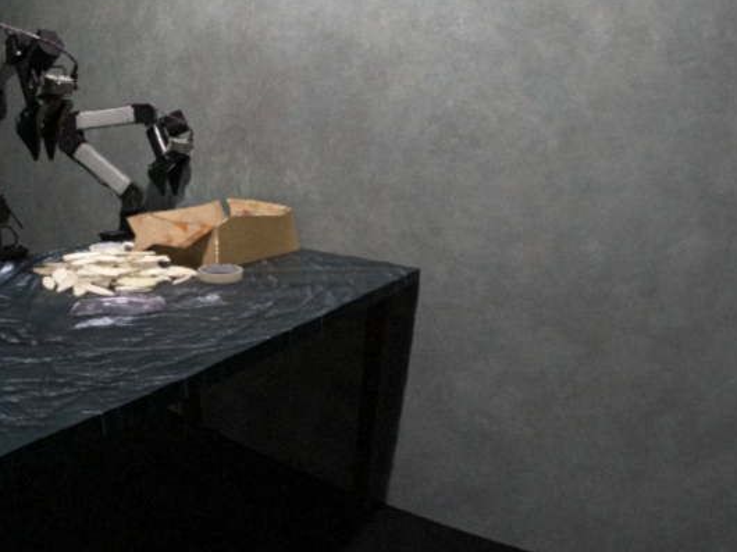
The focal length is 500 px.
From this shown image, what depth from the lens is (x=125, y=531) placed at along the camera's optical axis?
111.5cm

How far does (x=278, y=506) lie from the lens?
1.330 metres

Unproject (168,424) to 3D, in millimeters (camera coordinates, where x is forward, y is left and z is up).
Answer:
(1680, 720, -551)

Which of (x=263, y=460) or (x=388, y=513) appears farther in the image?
(x=263, y=460)

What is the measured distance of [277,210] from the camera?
4.384ft

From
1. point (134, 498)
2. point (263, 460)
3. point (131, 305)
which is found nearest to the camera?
point (131, 305)

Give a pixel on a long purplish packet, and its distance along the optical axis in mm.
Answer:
(123,306), 751 mm

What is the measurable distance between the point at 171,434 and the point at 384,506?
794 millimetres

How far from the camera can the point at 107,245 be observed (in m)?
1.196

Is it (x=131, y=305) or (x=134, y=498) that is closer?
(x=131, y=305)

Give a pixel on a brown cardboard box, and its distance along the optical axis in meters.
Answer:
[237, 235], 1.086 meters

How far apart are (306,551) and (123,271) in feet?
2.763

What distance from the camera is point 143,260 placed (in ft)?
3.245

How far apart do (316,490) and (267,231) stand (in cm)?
80.2

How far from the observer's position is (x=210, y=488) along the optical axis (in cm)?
136.6

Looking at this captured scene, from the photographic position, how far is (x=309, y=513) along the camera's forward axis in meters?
1.316

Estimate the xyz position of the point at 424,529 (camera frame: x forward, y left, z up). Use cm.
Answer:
(128.8, -17.5, -70.7)

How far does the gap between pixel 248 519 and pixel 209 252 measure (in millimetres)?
763

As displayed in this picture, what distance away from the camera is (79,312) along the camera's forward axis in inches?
28.12
